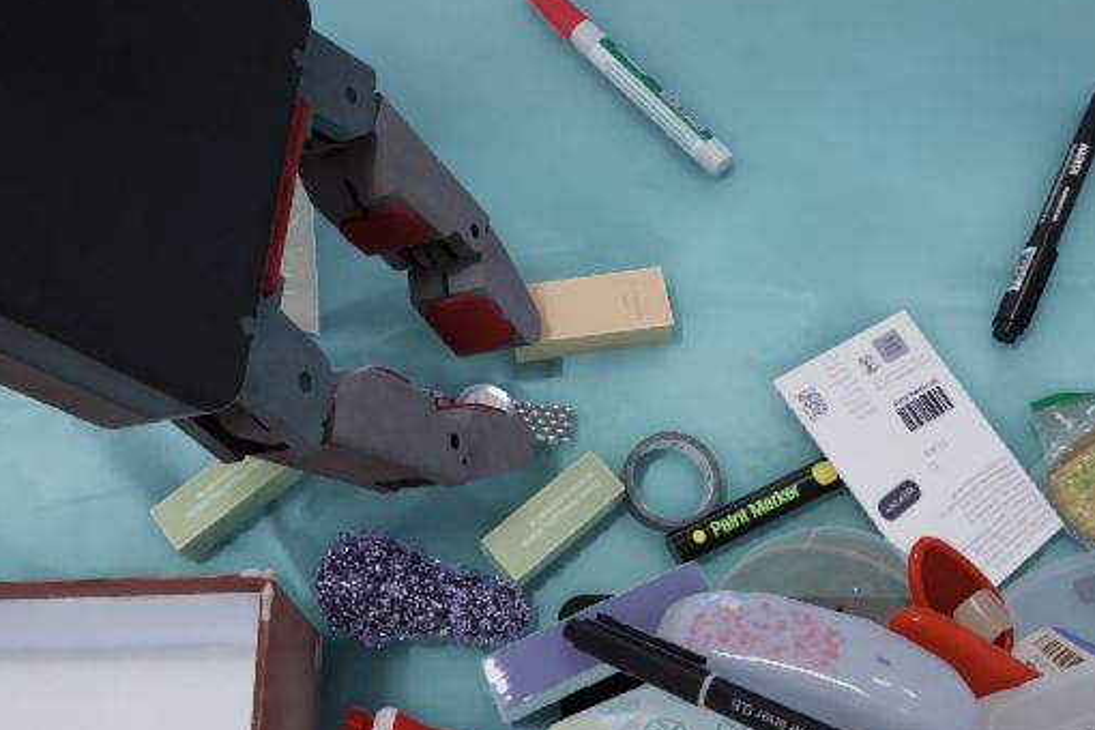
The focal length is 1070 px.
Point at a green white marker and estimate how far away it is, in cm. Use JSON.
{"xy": [673, 119], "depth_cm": 49.8}
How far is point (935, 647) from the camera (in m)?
0.320
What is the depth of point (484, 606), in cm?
40.1
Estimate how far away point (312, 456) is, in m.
0.327
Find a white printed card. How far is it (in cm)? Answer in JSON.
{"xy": [862, 409], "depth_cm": 43.1}
